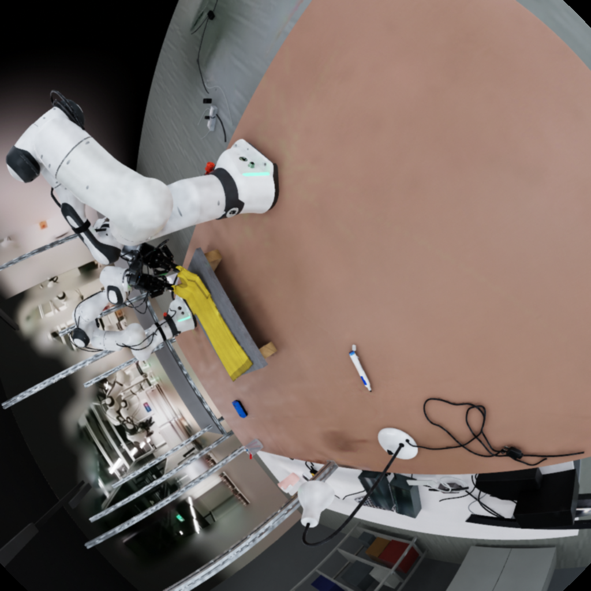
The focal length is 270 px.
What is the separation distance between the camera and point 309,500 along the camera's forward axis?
0.607 metres

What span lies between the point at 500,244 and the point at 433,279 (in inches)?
5.96

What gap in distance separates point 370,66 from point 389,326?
55.5cm

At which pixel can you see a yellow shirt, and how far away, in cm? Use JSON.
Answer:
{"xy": [189, 287], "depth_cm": 106.5}

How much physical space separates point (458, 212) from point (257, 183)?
1.483 feet

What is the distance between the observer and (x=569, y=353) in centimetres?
31.0

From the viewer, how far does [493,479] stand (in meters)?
0.523

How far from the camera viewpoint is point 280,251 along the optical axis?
76.1cm

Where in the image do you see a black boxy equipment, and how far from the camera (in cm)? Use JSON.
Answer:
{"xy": [522, 506], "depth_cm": 40.0}

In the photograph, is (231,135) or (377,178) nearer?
(377,178)

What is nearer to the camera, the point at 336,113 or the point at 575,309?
the point at 575,309

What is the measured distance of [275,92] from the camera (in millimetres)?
549

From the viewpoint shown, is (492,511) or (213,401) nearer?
(492,511)

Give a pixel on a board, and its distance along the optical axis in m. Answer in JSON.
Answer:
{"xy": [209, 261], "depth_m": 0.968}

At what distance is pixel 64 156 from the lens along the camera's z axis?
32.8 centimetres

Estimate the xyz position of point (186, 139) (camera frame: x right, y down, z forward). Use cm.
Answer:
(-105.7, -151.7, 223.0)

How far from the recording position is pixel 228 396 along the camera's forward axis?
5.353 ft

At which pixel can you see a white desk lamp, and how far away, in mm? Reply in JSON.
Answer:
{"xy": [389, 437], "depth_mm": 702}

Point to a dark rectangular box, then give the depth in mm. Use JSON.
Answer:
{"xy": [404, 497], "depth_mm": 820}

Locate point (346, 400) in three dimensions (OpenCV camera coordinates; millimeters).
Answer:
(160, 327, 806)

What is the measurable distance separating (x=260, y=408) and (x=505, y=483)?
1.154 m

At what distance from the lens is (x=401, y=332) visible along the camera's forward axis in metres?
0.577
